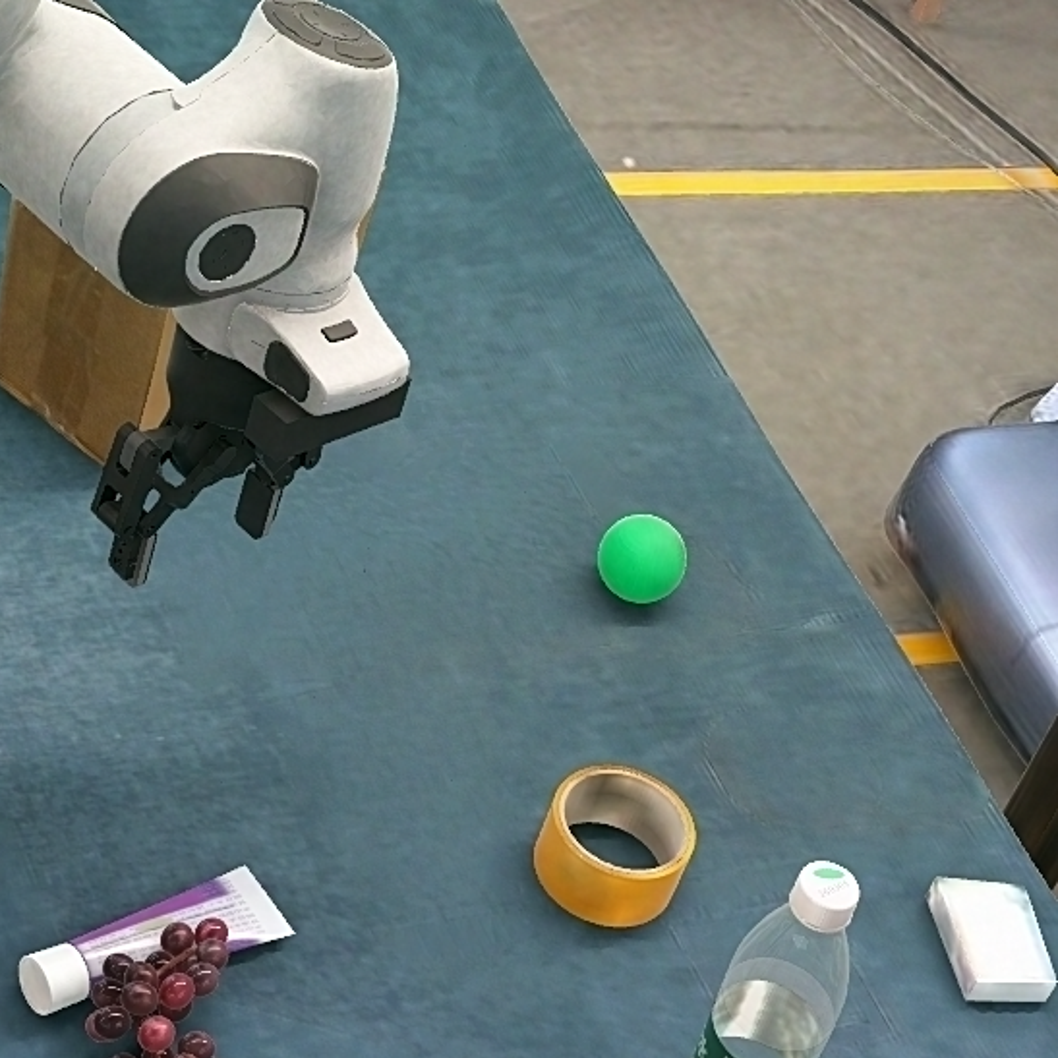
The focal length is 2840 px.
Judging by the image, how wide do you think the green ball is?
6 cm.
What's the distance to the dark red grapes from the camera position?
156 cm.
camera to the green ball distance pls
188 cm.
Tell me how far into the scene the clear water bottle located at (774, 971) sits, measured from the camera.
148 cm.
